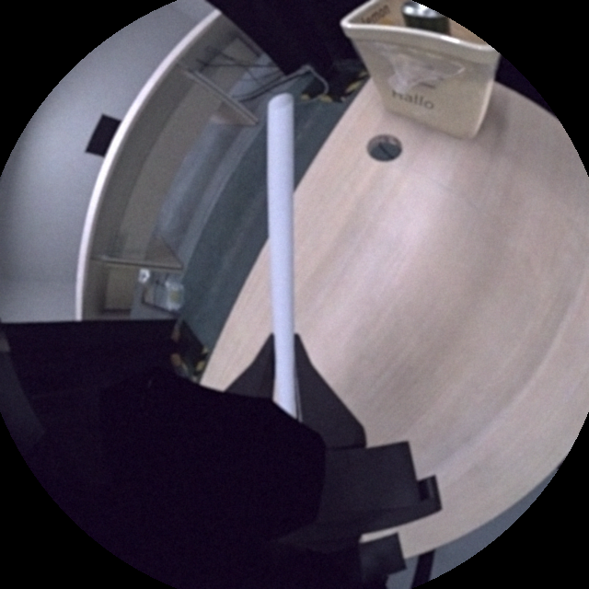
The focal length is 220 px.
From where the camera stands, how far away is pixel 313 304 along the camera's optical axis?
10.85 inches

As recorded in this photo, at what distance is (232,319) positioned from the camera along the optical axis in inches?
13.64

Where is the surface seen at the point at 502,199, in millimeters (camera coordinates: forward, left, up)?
(153, -242, 110)

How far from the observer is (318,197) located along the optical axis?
27.2 centimetres

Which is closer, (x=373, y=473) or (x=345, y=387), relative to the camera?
(x=373, y=473)

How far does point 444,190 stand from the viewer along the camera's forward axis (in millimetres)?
192

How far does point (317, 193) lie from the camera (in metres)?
0.27

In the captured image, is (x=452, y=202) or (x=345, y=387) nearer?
(x=452, y=202)

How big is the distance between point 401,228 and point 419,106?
166mm

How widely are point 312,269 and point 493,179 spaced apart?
0.878 ft

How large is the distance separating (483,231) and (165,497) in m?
0.29

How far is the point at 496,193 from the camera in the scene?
15.7 cm

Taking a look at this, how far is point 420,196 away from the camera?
0.680ft

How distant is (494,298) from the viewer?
6.54 inches

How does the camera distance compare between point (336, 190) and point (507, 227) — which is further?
point (336, 190)

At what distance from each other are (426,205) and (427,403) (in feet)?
0.75

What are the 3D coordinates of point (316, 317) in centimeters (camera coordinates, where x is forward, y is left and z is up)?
(27.3, -2.7, -3.0)
